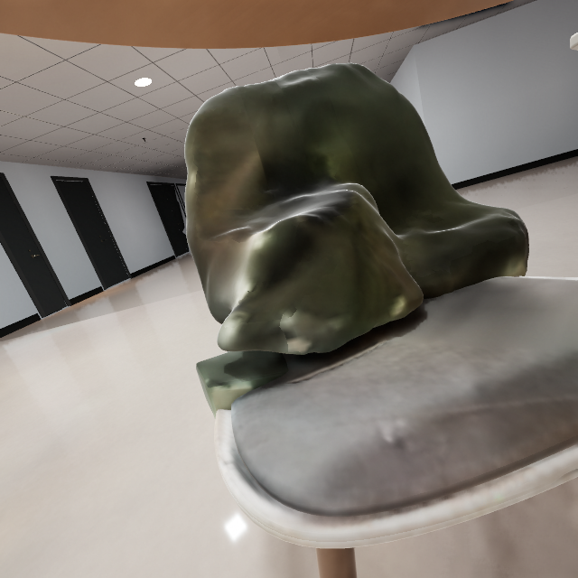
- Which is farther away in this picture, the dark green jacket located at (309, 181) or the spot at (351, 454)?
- the dark green jacket located at (309, 181)
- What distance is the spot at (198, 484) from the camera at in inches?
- 32.8 in
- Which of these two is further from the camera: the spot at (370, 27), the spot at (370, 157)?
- the spot at (370, 157)
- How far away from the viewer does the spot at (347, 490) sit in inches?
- 7.3 in
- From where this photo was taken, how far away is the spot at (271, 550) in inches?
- 24.4 in
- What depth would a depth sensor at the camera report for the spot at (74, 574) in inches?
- 27.1 in
